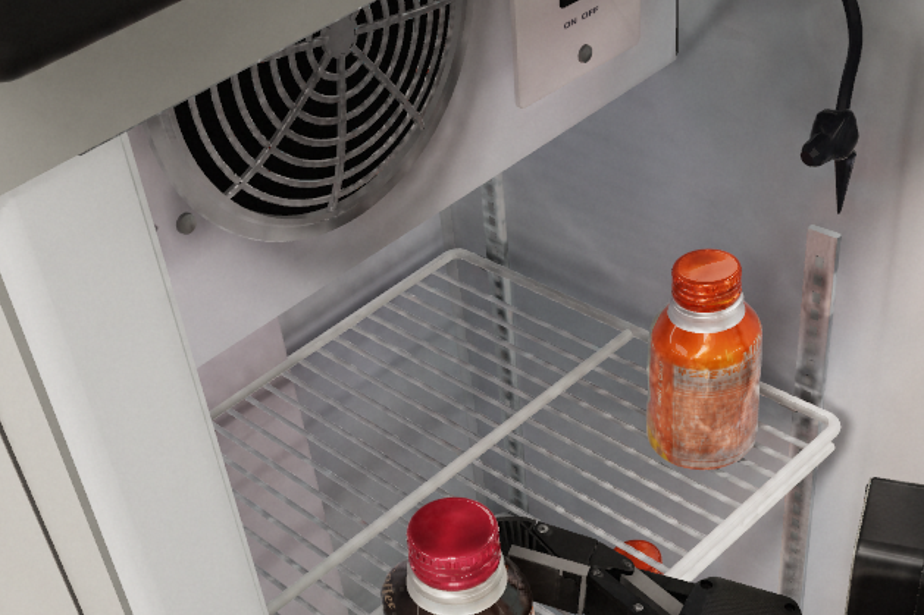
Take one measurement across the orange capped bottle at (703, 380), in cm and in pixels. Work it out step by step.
Actual size: about 6.3 cm
Edge pixels: (648, 380), (759, 380)
Size in pixels = 759 - 648 = 111 px
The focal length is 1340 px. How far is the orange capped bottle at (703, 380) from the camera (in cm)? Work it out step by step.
Distance from the camera = focal length * actual size / size in pixels = 1340 * 6.3 / 111 = 76.1 cm
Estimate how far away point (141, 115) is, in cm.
31.8
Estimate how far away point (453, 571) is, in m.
0.538
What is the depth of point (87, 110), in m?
0.307
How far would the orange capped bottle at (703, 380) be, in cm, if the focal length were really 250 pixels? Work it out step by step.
Distance from the camera = focal length * actual size / size in pixels = 250 * 6.3 / 111 = 14.2 cm
